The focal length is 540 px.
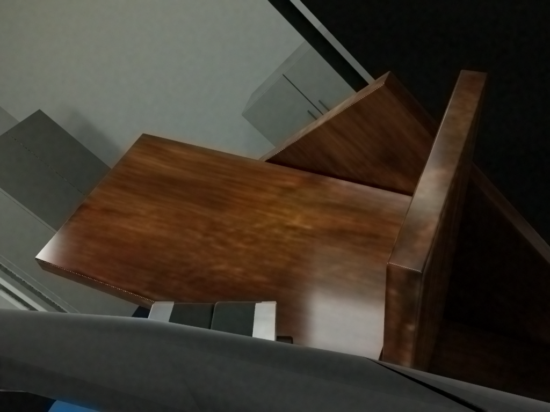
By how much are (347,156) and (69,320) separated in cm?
35.6

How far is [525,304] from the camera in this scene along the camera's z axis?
420mm

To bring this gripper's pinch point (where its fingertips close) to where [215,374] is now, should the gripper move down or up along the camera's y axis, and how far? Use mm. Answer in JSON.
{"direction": "up", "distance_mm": 19}

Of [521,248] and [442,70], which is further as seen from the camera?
[442,70]

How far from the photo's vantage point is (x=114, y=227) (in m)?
0.391

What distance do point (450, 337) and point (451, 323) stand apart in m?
0.015

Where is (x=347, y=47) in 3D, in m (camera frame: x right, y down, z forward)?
(0.081, -0.178, 0.603)

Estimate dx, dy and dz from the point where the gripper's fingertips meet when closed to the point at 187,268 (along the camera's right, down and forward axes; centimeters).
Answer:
(-4.5, 1.3, 22.9)

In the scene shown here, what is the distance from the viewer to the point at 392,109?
0.340 meters

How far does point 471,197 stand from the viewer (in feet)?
1.195

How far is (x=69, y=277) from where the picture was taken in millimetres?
378

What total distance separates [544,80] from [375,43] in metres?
0.192

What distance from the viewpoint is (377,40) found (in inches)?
23.47

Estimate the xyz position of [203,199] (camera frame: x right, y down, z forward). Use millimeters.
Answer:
(-53, -5, 400)

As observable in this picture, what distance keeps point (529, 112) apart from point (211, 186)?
1.345 feet

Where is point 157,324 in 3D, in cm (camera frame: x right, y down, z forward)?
(-0.8, 0.8, 3.8)

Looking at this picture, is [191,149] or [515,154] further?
[515,154]

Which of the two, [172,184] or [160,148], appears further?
[160,148]

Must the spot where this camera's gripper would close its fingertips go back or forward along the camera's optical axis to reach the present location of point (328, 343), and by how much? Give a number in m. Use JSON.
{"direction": "forward", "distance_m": 0.181}

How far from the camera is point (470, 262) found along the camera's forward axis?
411 mm

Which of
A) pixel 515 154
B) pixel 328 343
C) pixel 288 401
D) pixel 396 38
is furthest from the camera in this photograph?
pixel 515 154

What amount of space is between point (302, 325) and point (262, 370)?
299mm

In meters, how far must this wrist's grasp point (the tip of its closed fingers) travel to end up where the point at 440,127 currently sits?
0.178

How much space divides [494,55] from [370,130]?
12.35 inches

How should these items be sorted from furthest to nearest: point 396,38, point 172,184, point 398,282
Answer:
point 396,38 > point 172,184 > point 398,282

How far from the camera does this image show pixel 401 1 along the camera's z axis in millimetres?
575

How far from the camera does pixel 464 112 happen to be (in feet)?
0.886
